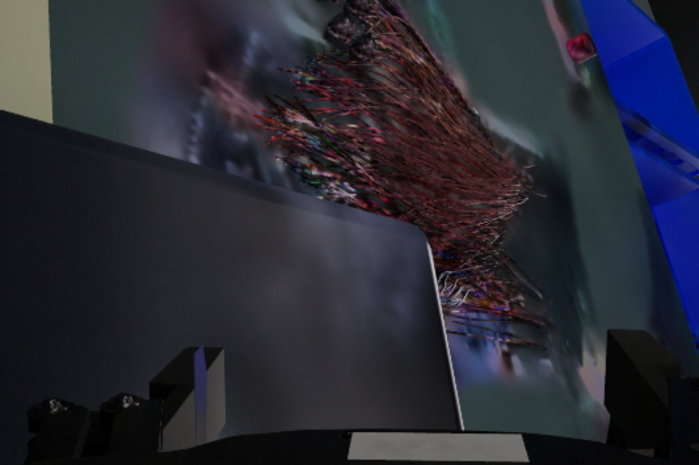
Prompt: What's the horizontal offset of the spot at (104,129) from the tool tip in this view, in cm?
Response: Left: 15.7 cm.

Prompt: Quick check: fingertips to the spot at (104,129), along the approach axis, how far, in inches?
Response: Approx. 10.3 in.

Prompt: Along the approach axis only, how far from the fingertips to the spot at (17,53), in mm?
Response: Approx. 240 mm.

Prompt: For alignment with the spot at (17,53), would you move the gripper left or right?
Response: Left.

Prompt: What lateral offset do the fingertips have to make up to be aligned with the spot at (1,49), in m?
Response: Left: 0.192 m.

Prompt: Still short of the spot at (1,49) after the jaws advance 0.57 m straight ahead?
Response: No.

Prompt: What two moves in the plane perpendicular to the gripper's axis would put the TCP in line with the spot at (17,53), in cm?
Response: Left: 18.7 cm, up: 7.0 cm.

